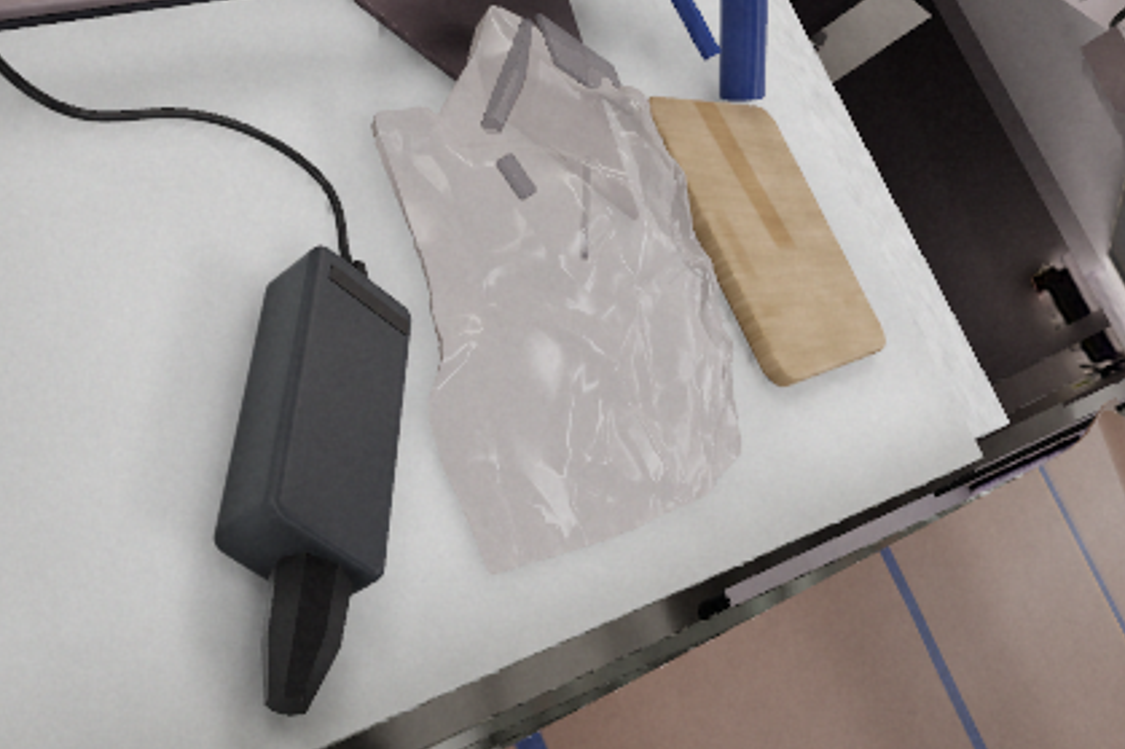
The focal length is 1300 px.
- the power brick at pixel (294, 433) how wide
- 48 millimeters
- Need the closer of the thin bag at pixel (551, 205) and the power brick at pixel (294, 433) to the camera.
- the power brick
